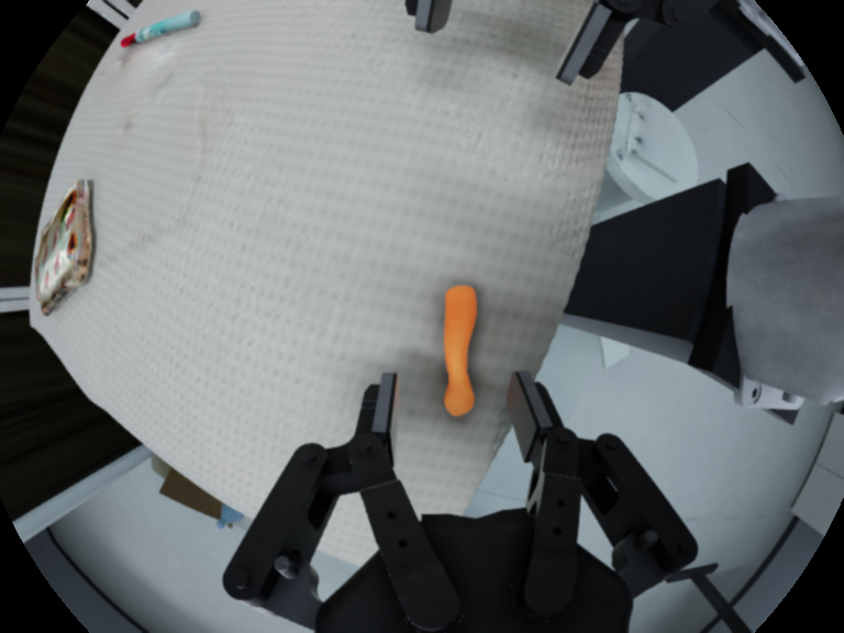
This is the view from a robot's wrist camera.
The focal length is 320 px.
Question: Looking at the image, how far left or right of the fingertips is the spot at (274, 234)? Give it in cm. No need to be exact. Reply in plain English.
Answer: About 11 cm to the left, I think.

Question: Approach-axis distance from fingertips to the shiny package, please. Give it in cm. No need to be exact. Reply in plain English.
Answer: Roughly 6 cm ahead of the tips.

Question: How much approach distance remains between the fingertips and the spot at (274, 234)? Give it in cm. No need to be exact. Reply in plain English.
Answer: Estimated 7 cm.

Question: Looking down from my wrist, is the shiny package off to my left?
Answer: Yes.

Question: How much farther forward along the approach axis is the spot at (543, 1) than the fingertips? Give it in cm. No need to be exact. Reply in plain English.
Answer: 14 cm.

